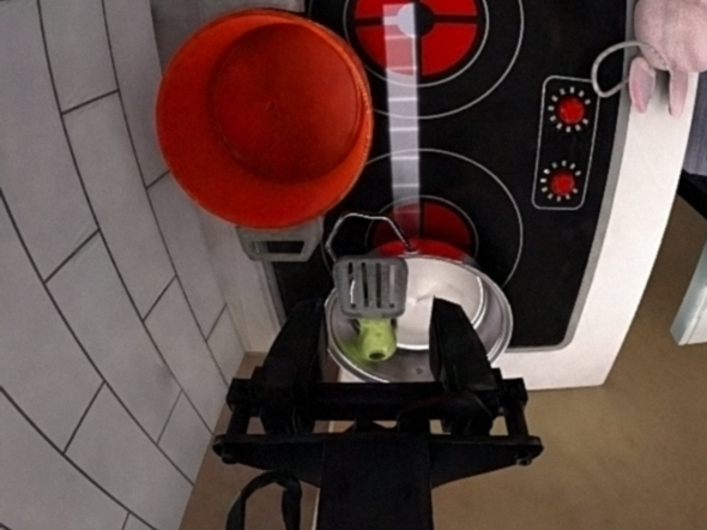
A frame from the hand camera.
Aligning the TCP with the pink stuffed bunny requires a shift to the right.
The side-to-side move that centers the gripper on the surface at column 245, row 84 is 6.0cm to the left.
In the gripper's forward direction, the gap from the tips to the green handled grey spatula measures 2.9cm.
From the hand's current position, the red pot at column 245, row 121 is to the left.
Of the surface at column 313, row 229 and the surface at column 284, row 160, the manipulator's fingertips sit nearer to the surface at column 313, row 229.
